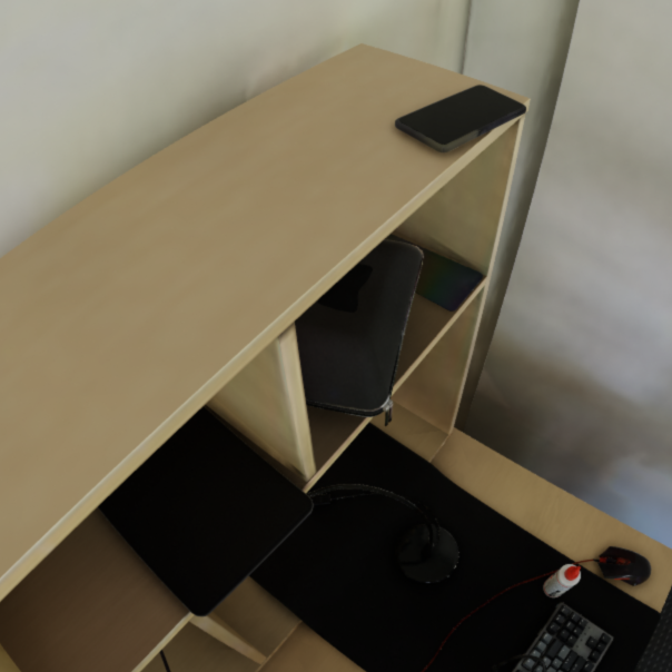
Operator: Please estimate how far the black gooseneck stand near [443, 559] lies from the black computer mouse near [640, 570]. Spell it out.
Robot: Three hundred eighty-nine millimetres
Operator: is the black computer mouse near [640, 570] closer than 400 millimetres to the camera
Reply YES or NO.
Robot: NO
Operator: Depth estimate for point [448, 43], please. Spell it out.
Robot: Nine hundred forty-eight millimetres
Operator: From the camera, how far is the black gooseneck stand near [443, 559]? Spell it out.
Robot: Nine hundred ninety-three millimetres
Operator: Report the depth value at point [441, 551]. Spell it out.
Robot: One thousand two millimetres
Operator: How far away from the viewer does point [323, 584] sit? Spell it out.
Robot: Nine hundred seventy-one millimetres
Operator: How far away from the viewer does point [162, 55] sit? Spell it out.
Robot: Five hundred two millimetres
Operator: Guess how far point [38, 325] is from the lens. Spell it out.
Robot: Three hundred ninety-six millimetres
